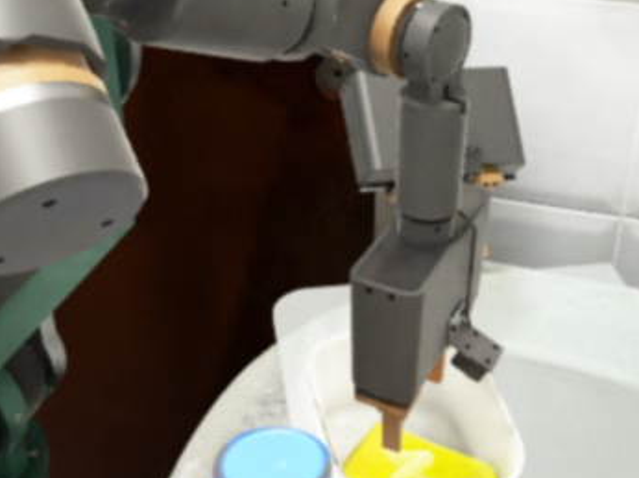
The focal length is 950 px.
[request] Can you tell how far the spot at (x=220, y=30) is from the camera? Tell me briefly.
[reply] The z-distance from the camera to the spot at (x=220, y=30) is 42.5cm.
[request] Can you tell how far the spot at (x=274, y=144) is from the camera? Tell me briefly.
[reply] The z-distance from the camera to the spot at (x=274, y=144) is 110.3cm.
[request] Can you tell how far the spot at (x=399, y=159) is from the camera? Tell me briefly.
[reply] The z-distance from the camera to the spot at (x=399, y=159) is 58.7cm.
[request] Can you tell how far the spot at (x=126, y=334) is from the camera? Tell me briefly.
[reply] The z-distance from the camera to the spot at (x=126, y=334) is 136.0cm.
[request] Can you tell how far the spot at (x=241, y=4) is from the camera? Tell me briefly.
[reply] The z-distance from the camera to the spot at (x=241, y=4) is 42.2cm.
